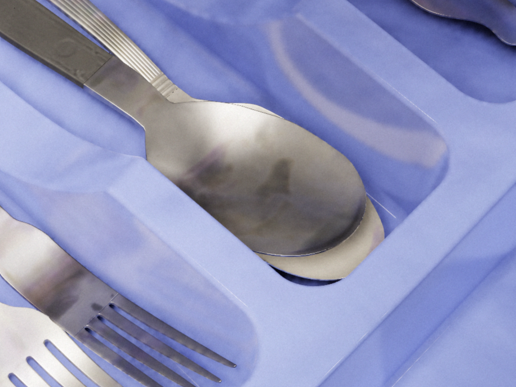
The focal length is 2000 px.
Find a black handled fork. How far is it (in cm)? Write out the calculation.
Location: (26, 248)
Edge pixels: (45, 314), (81, 264)
Span in pixels = √((81 - 45)² + (314 - 264)²) = 62 px
True span ≈ 1.6 cm
Depth = focal length × true span / span in pixels = 2000 × 1.6 / 62 = 51.6 cm
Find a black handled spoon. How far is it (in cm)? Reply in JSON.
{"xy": [270, 165], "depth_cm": 51.6}
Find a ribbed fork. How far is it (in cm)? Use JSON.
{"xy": [6, 343], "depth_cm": 49.3}
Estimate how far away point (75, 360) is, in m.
0.495
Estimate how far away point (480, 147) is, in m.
0.481
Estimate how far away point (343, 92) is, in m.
0.503
